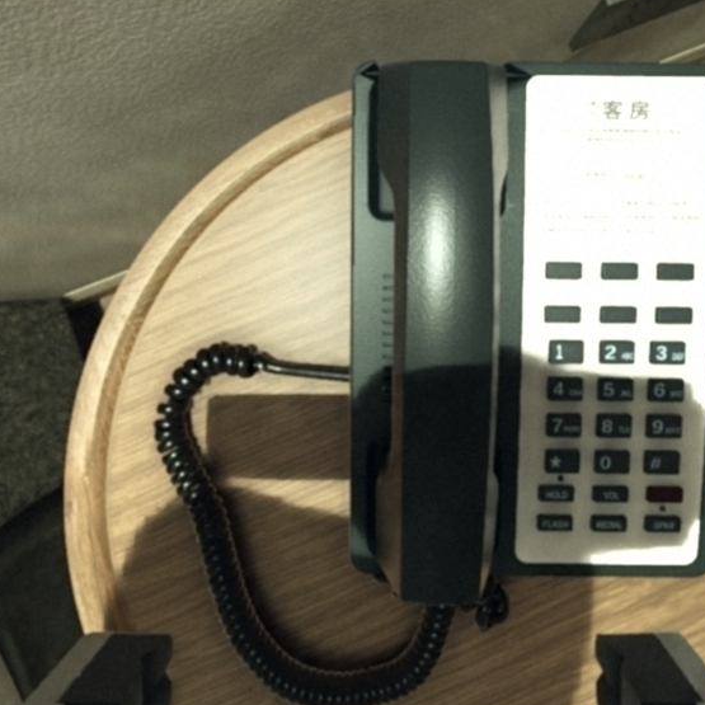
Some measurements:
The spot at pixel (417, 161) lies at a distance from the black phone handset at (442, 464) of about 3.9 inches.
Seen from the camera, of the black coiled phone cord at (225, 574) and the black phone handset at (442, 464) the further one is the black coiled phone cord.
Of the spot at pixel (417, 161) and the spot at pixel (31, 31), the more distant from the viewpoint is the spot at pixel (31, 31).
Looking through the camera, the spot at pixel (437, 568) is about 7.4 inches away.
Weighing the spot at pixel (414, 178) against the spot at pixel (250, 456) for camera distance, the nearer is the spot at pixel (414, 178).
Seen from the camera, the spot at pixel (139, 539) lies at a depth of 10.5 inches.
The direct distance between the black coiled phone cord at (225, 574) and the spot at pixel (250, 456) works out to 1.9 inches.
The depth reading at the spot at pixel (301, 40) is 10.2 inches.
